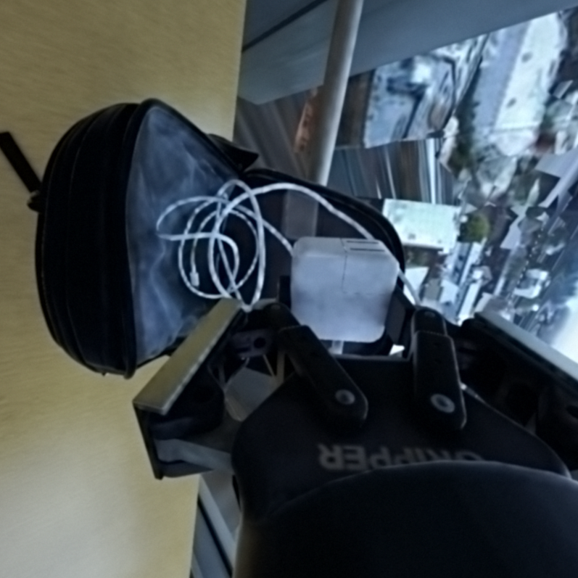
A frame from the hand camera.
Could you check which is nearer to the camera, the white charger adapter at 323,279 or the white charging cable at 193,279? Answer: white charger adapter
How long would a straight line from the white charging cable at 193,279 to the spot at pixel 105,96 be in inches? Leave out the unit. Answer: 12.3
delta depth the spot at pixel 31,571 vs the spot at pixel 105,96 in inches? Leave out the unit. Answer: 6.1
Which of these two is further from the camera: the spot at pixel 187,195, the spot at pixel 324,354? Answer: spot at pixel 187,195
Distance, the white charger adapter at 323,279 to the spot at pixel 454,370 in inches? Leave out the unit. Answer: 2.9
